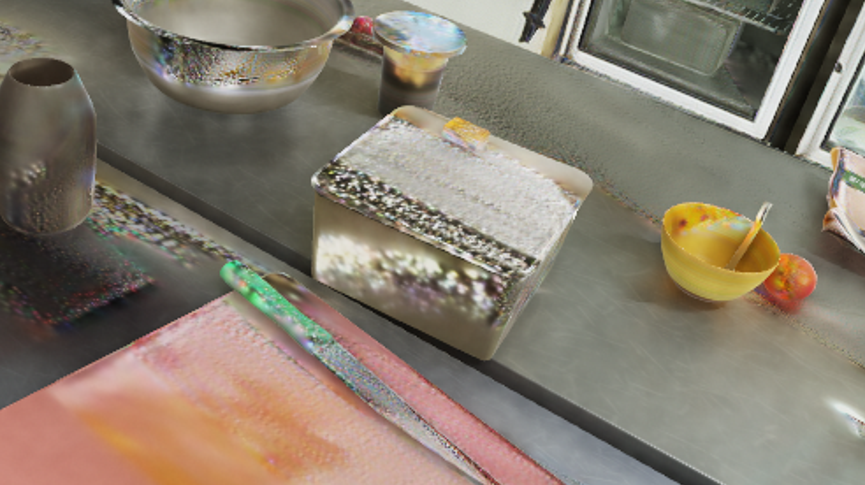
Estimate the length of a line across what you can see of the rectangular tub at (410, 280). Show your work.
Actual span: about 19.9 cm
Edges: (311, 267), (537, 287)
Span in the image = sqrt((537 - 311)^2 + (287 - 267)^2) = 227 px
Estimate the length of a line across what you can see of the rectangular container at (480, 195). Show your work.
Actual span: about 20.2 cm
Edges: (357, 140), (560, 231)
Span in the image = sqrt((560 - 357)^2 + (231 - 140)^2) = 222 px
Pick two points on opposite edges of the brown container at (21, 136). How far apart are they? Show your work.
Actual span: about 15.8 cm
Edges: (42, 57), (42, 233)
Span in the image = 233 - 57 = 176 px
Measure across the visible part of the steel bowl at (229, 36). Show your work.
Actual span: about 23.7 cm
Edges: (128, 32), (344, 32)
Span in the image = 344 - 128 = 216 px
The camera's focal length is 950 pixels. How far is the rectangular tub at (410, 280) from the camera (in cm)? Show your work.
Depth = focal length * actual span / span in the image = 950 * 19.9 / 227 = 83.3 cm
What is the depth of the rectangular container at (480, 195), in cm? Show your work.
Depth = focal length * actual span / span in the image = 950 * 20.2 / 222 = 86.4 cm
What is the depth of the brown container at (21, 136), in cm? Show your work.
Depth = focal length * actual span / span in the image = 950 * 15.8 / 176 = 85.3 cm
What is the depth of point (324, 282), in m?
0.856
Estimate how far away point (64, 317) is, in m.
0.794
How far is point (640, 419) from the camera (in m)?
0.777
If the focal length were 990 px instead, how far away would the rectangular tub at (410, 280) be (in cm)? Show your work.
Depth = focal length * actual span / span in the image = 990 * 19.9 / 227 = 86.8 cm
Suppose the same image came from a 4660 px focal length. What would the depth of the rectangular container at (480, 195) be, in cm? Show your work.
Depth = focal length * actual span / span in the image = 4660 * 20.2 / 222 = 424.0 cm
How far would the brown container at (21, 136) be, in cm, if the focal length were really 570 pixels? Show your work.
Depth = focal length * actual span / span in the image = 570 * 15.8 / 176 = 51.2 cm
